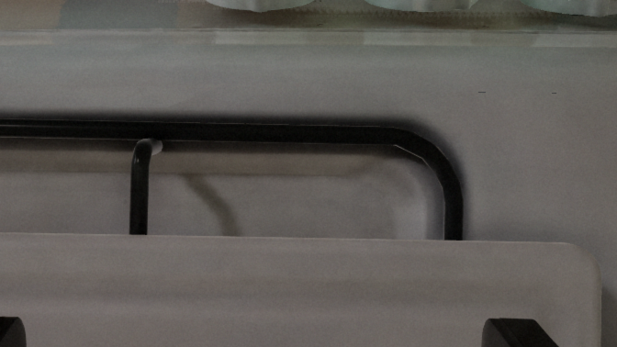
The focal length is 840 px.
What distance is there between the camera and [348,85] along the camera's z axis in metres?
0.32

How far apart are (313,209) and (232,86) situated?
6.2 centimetres

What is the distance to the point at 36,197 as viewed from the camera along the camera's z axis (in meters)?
0.34

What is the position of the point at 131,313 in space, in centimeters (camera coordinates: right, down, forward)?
(-5.7, 4.6, 27.2)

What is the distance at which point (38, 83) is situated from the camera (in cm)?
31.1

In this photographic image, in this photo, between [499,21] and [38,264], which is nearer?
[38,264]

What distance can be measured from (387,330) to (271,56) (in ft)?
0.36

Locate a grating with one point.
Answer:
(37, 128)

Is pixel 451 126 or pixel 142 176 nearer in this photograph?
pixel 142 176

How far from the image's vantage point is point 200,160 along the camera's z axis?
1.076 ft

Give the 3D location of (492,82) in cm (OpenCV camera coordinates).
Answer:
(6.8, -3.4, 31.7)

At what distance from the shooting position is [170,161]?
0.33 meters

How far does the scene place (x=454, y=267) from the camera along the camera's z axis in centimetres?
27.5

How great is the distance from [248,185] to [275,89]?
4.6 cm

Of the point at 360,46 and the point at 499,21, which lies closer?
the point at 360,46

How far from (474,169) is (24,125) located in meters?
0.17

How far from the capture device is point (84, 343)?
0.27m

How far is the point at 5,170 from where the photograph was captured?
0.33 meters
